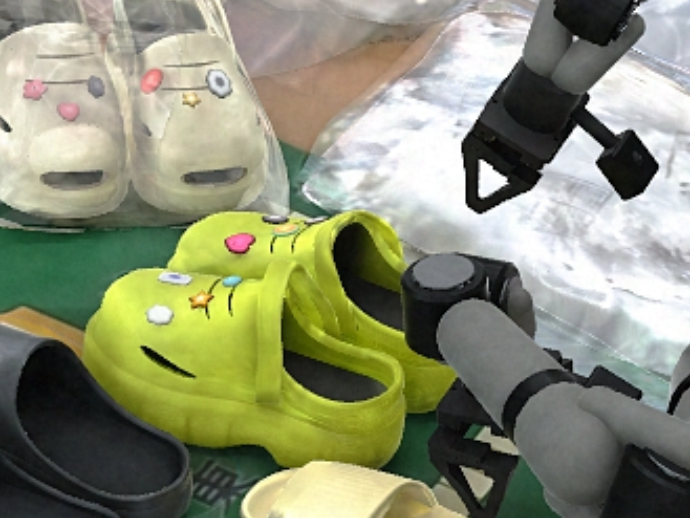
Is the spot at (x=592, y=426) nearer to the camera than the spot at (x=200, y=437), or the other way round? Answer: The spot at (x=592, y=426)
What is the depth value of the spot at (x=93, y=141)? Report lengths in m. Answer: Around 4.26 m
Please verify whether the lens is less than 3 m from the spot at (x=141, y=282). Return a boolean. Answer: False
Compute the depth of the spot at (x=103, y=164) in camera coordinates. Report lengths in m. Answer: Around 4.26 m
Give the depth of the spot at (x=42, y=403) relative to the camera. Report lengths in m. Answer: Around 4.06 m
If I'm looking through this camera, how far away is the spot at (x=189, y=439)? Report lengths in m. Answer: Around 4.08 m
